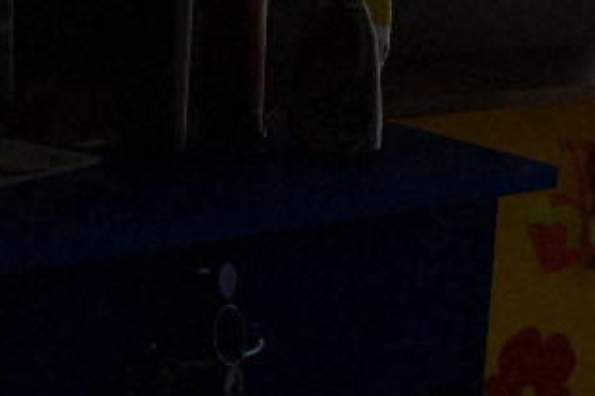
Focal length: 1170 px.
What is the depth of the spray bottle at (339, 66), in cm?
87.4
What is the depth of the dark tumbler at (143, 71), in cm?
85.7
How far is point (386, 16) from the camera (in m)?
1.174
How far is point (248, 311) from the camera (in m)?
0.771
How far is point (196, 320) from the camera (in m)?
0.751
